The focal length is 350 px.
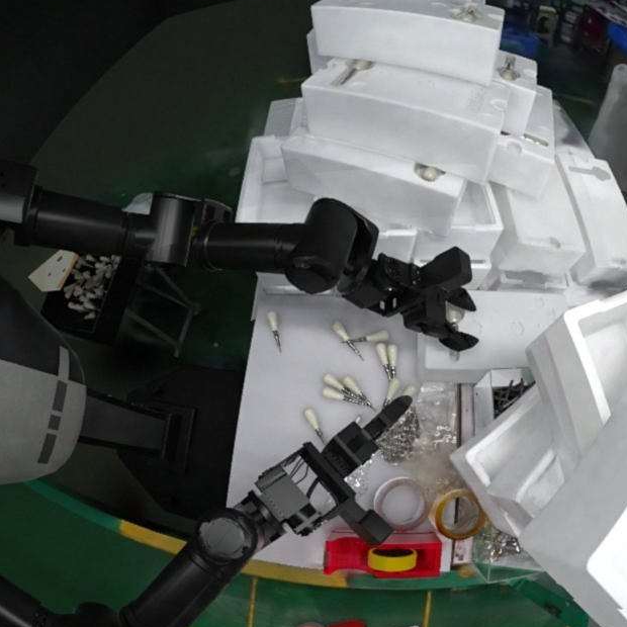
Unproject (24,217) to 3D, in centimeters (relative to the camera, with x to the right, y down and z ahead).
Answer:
(-37.1, -11.4, 32.6)

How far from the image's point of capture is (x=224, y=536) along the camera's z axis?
13.03 inches

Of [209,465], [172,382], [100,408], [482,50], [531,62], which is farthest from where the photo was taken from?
[172,382]

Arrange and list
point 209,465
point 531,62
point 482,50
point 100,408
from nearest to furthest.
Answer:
point 482,50
point 531,62
point 100,408
point 209,465

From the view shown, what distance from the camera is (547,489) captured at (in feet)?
1.17

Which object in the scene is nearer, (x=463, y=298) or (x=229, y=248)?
(x=229, y=248)

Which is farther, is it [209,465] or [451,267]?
[209,465]

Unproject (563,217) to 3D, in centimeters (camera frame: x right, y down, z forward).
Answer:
(51.0, -18.7, 56.2)

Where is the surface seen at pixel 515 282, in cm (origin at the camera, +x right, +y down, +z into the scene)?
(42.7, -6.0, 65.1)

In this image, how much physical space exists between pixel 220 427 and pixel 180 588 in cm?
88.9

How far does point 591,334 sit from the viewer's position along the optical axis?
0.33m

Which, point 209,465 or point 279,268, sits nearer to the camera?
point 279,268

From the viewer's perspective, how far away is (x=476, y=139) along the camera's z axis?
0.41 meters

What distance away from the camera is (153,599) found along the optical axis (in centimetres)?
28.9

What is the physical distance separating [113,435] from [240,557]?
69.2 cm

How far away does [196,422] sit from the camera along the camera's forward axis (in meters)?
1.19

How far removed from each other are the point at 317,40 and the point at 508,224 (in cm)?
51.1

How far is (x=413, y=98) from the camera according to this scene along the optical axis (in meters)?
0.44

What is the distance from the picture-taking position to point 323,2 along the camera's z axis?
1.464 feet

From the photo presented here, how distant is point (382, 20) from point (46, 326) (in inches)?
28.18

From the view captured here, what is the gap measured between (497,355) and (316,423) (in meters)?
0.38

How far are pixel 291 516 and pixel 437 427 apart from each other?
372mm

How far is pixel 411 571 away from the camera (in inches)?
18.34
